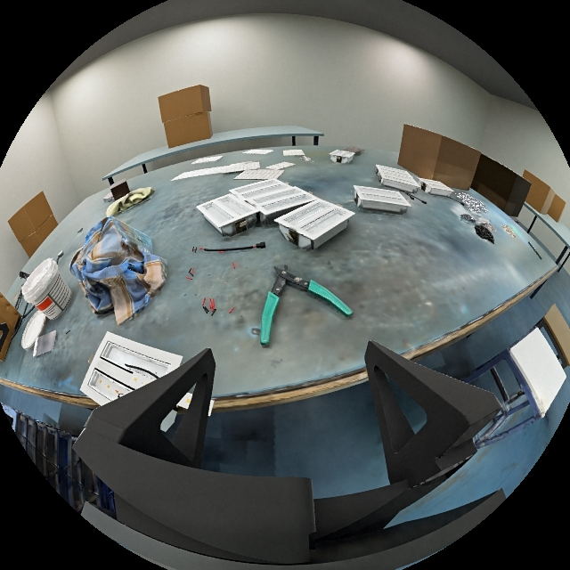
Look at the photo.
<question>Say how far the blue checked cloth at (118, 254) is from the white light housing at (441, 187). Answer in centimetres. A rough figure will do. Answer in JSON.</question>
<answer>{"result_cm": 110}</answer>
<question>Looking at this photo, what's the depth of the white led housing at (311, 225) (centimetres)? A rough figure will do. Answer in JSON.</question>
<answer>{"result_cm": 41}</answer>
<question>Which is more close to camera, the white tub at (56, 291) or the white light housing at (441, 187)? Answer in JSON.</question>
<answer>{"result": "white tub"}</answer>
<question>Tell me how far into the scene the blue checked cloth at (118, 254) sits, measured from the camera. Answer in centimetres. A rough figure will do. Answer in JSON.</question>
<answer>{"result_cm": 30}</answer>
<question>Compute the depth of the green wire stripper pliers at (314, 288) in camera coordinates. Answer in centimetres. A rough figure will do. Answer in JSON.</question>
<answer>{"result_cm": 33}</answer>
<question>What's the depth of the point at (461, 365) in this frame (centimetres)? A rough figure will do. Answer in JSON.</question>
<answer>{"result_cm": 93}</answer>
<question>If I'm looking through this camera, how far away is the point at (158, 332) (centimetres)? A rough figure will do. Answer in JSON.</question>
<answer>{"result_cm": 29}</answer>
